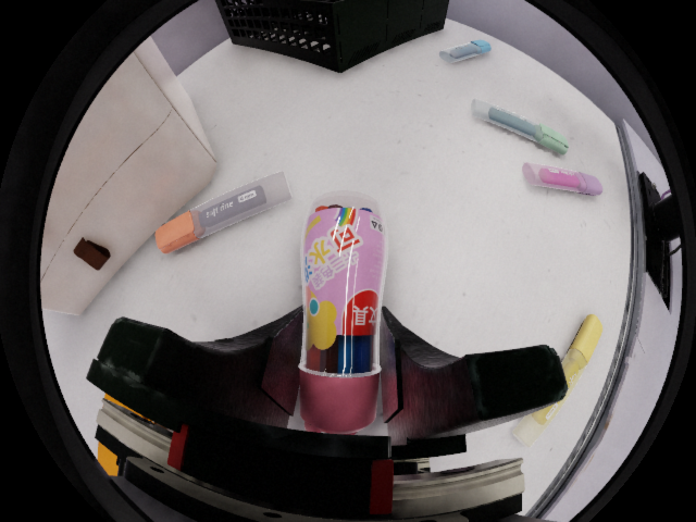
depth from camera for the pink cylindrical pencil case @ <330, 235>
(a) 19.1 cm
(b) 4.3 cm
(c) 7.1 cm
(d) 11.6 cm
(d) 11.6 cm
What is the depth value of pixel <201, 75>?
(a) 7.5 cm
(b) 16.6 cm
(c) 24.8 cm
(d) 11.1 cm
(c) 24.8 cm
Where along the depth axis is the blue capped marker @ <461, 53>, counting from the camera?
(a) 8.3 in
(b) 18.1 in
(a) 8.3 in
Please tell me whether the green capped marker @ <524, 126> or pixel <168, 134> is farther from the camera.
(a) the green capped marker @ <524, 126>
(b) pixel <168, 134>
(a) the green capped marker @ <524, 126>
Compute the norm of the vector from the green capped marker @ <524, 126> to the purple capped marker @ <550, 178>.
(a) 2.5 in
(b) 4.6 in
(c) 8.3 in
(a) 2.5 in
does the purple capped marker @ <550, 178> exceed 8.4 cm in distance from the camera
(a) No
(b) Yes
(b) Yes
